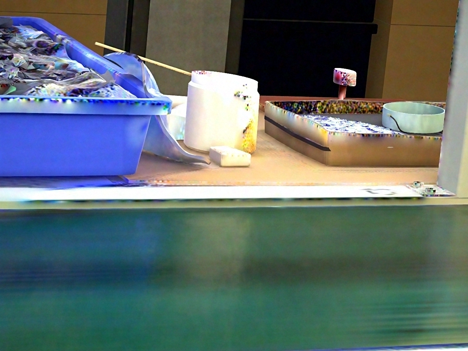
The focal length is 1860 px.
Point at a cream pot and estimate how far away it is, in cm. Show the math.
Pixel: (220, 101)
Opposite edges: (186, 110), (258, 116)
Size in the image = √((258 − 186)² + (116 − 110)²) = 72 px
Actual size ≈ 7.1 cm
Distance = focal length × actual size / size in the image = 1860 × 7.1 / 72 = 183.4 cm
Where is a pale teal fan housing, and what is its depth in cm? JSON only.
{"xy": [425, 114], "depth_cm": 197.4}
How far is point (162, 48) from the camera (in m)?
2.210
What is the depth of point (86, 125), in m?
1.663
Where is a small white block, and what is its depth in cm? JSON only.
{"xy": [242, 157], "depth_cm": 177.7}
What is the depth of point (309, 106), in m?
1.971
